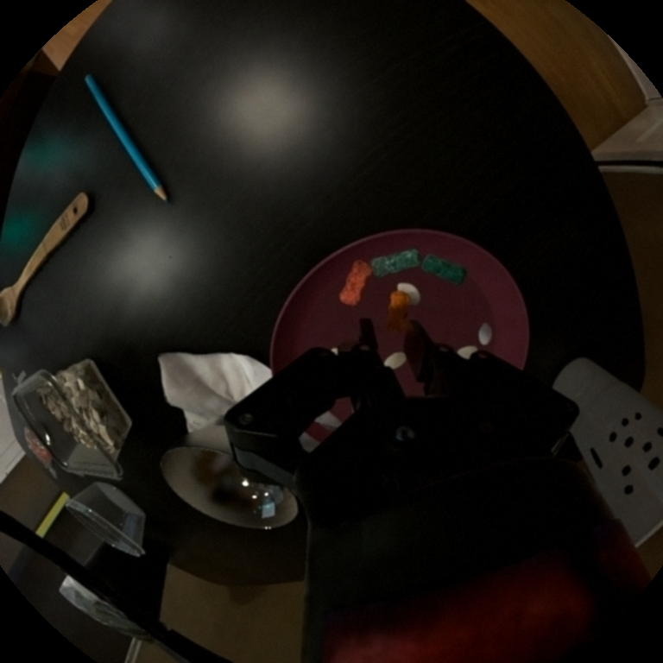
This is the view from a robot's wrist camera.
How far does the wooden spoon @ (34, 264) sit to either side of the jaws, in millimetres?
Left 351 mm
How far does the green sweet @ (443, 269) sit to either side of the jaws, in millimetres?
Right 35 mm
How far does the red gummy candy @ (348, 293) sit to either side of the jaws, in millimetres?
Left 24 mm
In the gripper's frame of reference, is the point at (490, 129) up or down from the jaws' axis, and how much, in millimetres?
Up 139 mm
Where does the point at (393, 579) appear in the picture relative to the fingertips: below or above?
Below
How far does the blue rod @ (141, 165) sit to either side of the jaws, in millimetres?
Left 168 mm
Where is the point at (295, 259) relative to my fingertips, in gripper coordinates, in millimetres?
Left 58 mm, up 41 mm, forward 24 mm
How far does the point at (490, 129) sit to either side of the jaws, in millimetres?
Right 70 mm
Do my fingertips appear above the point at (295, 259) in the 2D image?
No
